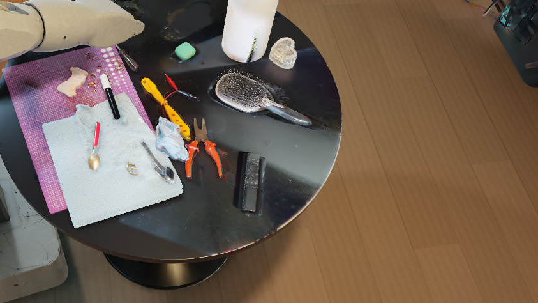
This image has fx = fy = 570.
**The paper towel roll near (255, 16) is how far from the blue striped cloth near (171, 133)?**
around 0.37 metres

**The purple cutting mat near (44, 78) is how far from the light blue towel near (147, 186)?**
around 0.42 metres

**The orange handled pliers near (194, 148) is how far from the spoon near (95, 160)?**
around 0.24 metres

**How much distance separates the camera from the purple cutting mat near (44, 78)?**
around 1.49 metres

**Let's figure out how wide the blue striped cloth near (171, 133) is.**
around 0.06 metres

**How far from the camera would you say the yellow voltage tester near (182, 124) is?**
around 1.43 metres

